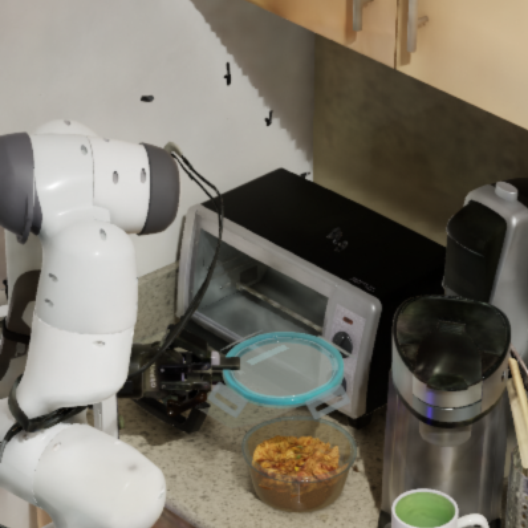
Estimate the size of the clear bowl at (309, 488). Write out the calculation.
True size ≈ 14.1 cm
Edges: (248, 464), (352, 464)
Size in the image = 352 - 248 = 104 px
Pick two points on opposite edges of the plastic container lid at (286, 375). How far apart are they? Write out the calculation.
True size ≈ 16.1 cm
Edges: (223, 373), (343, 378)
Size in the image = sqrt((343 - 223)^2 + (378 - 373)^2) = 120 px
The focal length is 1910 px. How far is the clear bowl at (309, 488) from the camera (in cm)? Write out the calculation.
Depth = focal length * true size / size in the image = 1910 * 14.1 / 104 = 259.0 cm
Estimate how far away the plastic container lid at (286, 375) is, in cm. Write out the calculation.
Depth = focal length * true size / size in the image = 1910 * 16.1 / 120 = 256.3 cm
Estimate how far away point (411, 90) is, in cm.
287.6
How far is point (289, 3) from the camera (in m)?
2.527
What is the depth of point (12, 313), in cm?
229.9
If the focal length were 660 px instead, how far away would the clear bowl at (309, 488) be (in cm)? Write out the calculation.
Depth = focal length * true size / size in the image = 660 * 14.1 / 104 = 89.5 cm
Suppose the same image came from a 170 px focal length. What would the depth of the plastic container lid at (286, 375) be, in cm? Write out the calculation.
Depth = focal length * true size / size in the image = 170 * 16.1 / 120 = 22.8 cm
